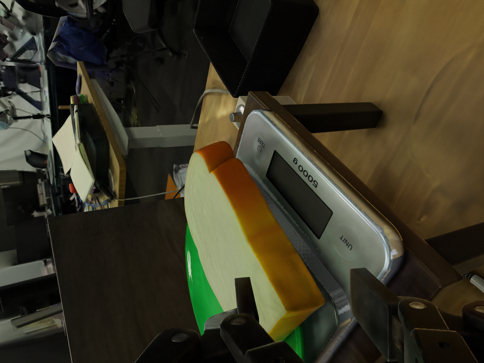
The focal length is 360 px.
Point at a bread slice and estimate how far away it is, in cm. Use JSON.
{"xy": [234, 237], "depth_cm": 21.0}
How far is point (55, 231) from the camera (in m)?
0.572
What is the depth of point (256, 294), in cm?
20.0
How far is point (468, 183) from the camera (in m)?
0.296
